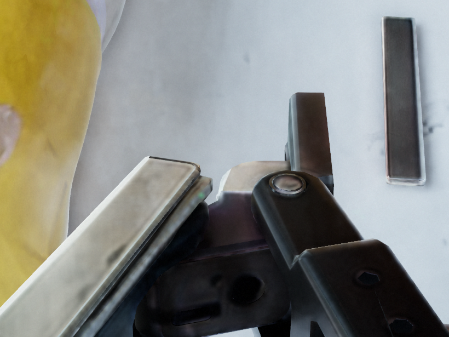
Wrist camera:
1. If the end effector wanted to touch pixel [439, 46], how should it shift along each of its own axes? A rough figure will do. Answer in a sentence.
The gripper should go 0.02 m right, 0.01 m down and 0.08 m forward.
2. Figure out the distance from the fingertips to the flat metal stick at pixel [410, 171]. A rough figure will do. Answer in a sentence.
It measures 0.05 m.
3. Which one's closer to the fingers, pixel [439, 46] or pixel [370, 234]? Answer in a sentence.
Closest is pixel [370, 234].
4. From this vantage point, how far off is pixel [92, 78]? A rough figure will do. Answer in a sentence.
That's 0.20 m.
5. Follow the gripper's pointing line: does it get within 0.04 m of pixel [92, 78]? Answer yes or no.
no
